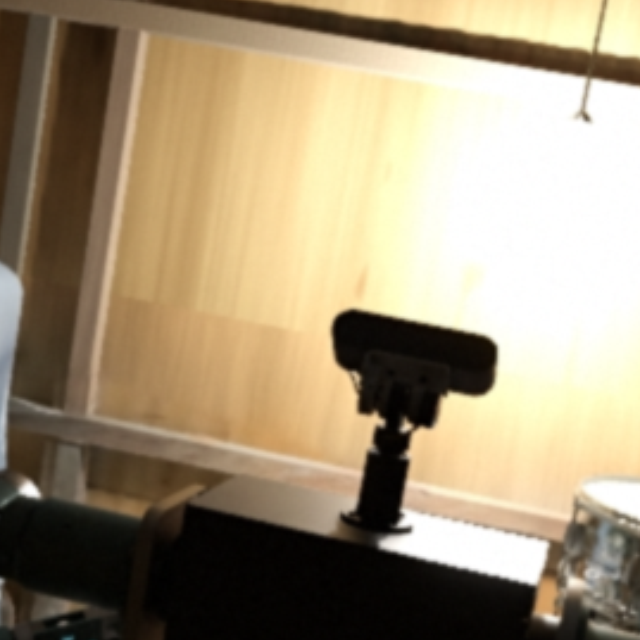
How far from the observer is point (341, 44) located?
206.3cm

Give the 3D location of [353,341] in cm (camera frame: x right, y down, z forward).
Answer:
(3.1, 2.0, 112.7)

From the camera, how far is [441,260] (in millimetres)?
2106

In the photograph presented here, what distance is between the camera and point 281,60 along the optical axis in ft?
7.016

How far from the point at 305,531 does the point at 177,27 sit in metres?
1.278

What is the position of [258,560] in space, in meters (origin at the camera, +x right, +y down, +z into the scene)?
(-0.053, 0.209, 1.062)

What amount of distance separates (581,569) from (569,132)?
2.079ft

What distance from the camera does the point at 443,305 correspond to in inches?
83.03

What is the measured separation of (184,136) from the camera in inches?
85.74

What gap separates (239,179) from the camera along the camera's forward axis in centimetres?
216.4

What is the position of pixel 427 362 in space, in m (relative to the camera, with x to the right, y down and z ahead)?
(0.096, 0.039, 1.103)

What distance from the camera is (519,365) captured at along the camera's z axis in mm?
2089

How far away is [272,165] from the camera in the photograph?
7.058ft

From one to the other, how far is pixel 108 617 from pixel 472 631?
2.125 ft

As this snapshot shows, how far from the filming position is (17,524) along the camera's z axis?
3.832 feet

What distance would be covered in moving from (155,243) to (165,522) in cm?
114.0
